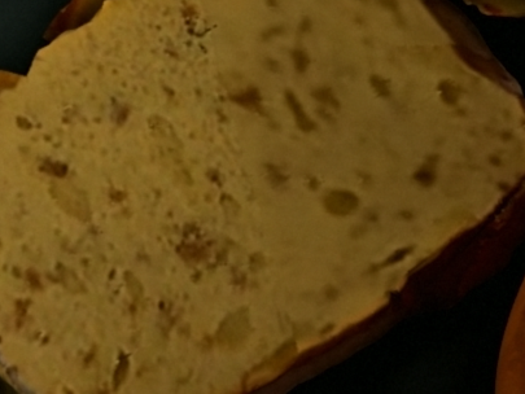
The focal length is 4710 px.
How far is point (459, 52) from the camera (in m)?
0.89
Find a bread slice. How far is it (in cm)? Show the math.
Pixel: (248, 170)
Endpoints: (62, 9), (344, 360)
Size in pixels = √((344 − 62)² + (360 − 9)²) = 450 px
True size ≈ 8.7 cm
Depth = focal length × true size ÷ size in pixels = 4710 × 8.7 ÷ 450 = 91.1 cm
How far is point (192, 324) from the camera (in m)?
0.85
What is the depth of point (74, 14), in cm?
89.0
